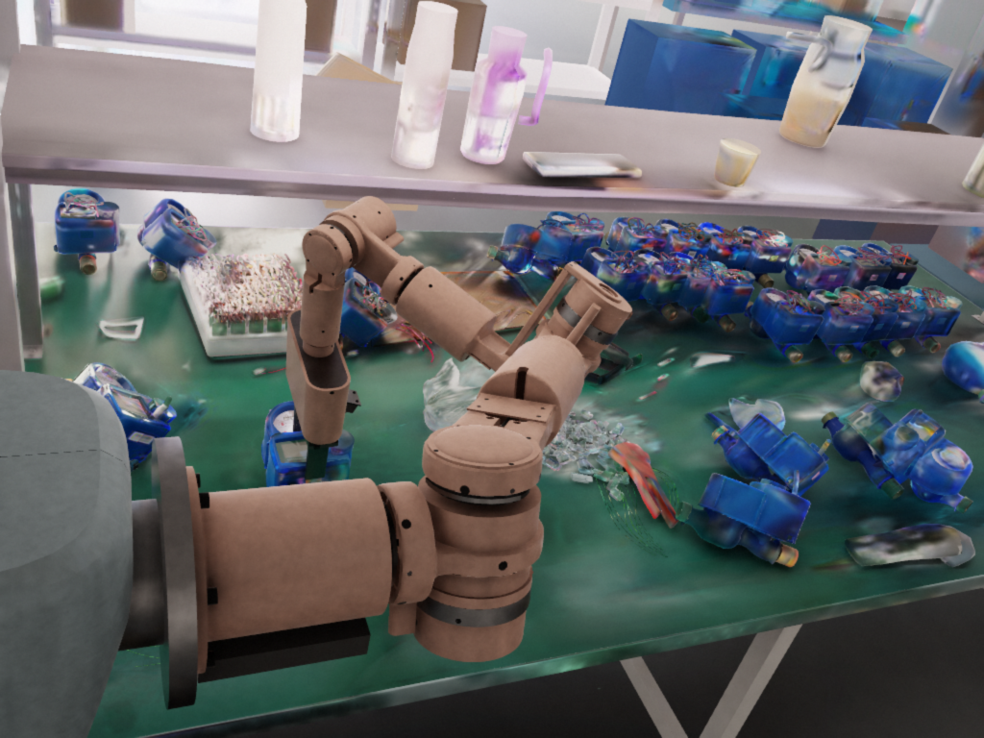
Looking at this picture, how long is the white bottle at pixel (409, 133)? About 0.208 meters.
How wide is the white bottle at pixel (409, 133), for grasping purposes? Something like 0.057 meters.
Who's closer to the camera, the violet bottle at pixel (504, 98) or the blue meter at pixel (88, 236)? The violet bottle is nearer the lens.
